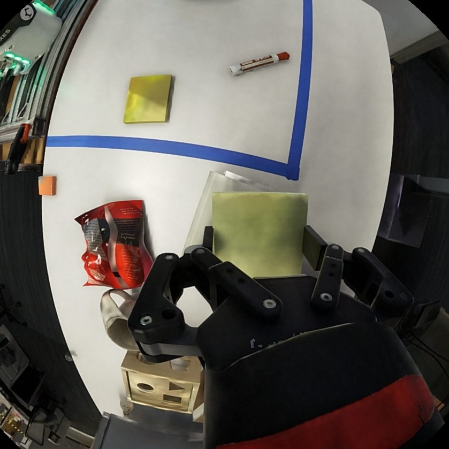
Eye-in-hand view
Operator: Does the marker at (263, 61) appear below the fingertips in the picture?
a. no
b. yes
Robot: a. no
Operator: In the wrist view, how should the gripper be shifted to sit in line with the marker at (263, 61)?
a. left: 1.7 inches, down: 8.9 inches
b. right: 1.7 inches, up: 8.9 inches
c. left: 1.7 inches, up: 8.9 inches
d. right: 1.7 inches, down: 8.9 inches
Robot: b. right: 1.7 inches, up: 8.9 inches
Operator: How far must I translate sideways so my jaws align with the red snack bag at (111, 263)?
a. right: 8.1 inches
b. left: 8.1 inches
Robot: b. left: 8.1 inches
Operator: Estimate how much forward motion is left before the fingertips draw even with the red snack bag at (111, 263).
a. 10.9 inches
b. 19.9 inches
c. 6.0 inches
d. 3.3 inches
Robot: d. 3.3 inches
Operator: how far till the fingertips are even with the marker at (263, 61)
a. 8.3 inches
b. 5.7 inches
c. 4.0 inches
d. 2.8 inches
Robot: a. 8.3 inches
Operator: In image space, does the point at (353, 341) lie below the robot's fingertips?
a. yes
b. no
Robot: a. yes
